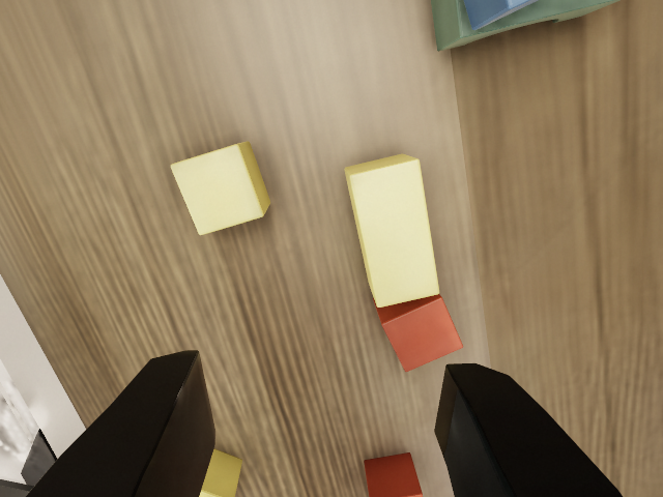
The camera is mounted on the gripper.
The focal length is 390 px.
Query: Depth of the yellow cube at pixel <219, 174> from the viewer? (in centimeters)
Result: 14.8 centimetres
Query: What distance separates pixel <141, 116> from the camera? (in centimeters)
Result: 16.7 centimetres
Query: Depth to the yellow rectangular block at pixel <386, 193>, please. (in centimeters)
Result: 15.3 centimetres
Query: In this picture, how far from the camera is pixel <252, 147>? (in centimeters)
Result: 17.3 centimetres
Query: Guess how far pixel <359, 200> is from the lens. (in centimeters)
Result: 15.4 centimetres
